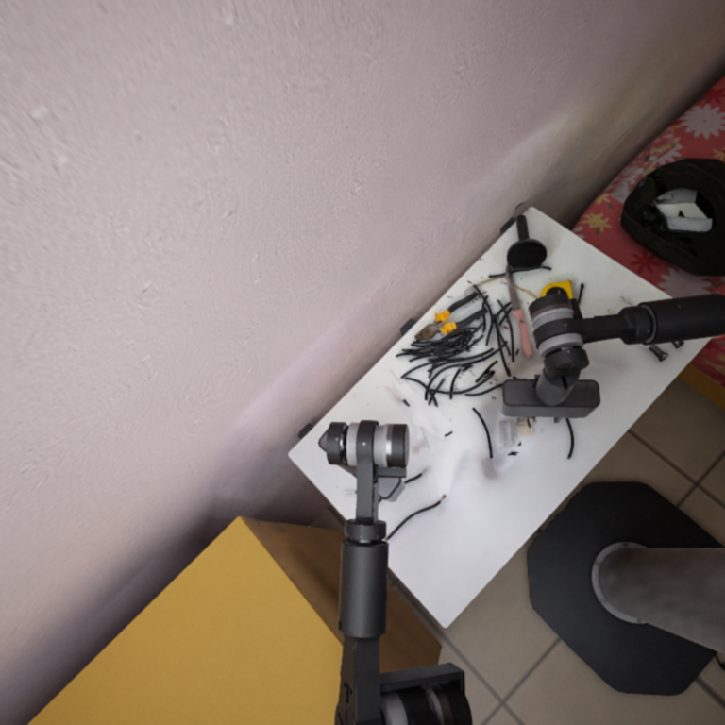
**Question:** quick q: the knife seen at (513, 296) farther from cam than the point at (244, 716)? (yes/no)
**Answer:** Yes.

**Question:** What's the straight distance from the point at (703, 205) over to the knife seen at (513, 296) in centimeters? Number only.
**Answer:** 63.6

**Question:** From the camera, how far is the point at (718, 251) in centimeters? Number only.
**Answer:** 119.2

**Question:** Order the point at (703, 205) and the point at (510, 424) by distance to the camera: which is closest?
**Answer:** point at (510, 424)

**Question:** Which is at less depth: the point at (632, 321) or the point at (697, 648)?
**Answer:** point at (632, 321)

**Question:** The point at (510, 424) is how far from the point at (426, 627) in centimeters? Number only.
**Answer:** 89.7

